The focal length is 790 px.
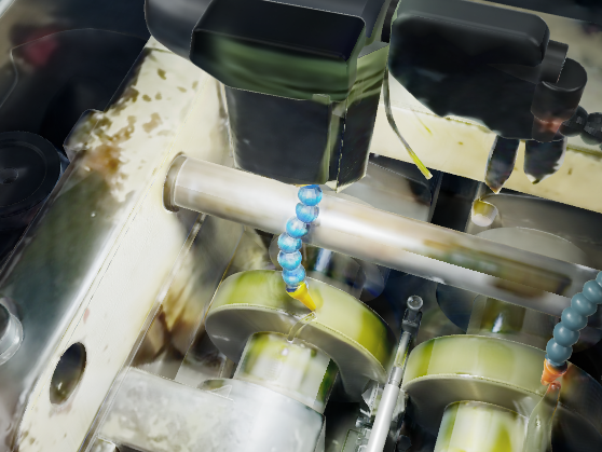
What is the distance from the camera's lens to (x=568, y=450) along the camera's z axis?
626 mm

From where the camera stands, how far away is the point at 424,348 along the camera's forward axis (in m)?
0.628

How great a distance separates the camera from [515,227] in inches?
26.47

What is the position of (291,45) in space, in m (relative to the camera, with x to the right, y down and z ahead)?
(-0.004, -0.080, 0.349)

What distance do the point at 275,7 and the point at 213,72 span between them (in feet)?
0.146

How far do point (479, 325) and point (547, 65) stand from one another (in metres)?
0.336

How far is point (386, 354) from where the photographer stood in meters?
0.638

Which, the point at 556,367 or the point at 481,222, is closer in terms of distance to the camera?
the point at 556,367

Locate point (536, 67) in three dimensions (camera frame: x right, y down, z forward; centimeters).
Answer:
(10.9, -7.4, 36.5)

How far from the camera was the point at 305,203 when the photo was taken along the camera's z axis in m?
0.537

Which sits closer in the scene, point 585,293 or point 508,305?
point 585,293

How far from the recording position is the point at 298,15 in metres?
0.359

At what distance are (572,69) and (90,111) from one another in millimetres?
360

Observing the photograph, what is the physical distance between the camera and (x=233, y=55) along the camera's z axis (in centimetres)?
36.6

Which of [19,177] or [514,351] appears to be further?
[19,177]

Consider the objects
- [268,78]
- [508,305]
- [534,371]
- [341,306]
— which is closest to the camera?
[268,78]

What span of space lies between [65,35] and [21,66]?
0.050m

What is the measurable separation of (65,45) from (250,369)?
0.336 meters

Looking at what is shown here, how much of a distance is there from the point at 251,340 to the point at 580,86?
0.371 metres

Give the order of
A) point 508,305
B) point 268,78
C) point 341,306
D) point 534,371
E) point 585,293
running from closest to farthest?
point 268,78 < point 585,293 < point 534,371 < point 341,306 < point 508,305

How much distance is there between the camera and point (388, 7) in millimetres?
379

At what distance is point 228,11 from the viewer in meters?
0.365

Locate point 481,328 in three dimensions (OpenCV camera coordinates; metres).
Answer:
(0.149, 0.085, 0.654)
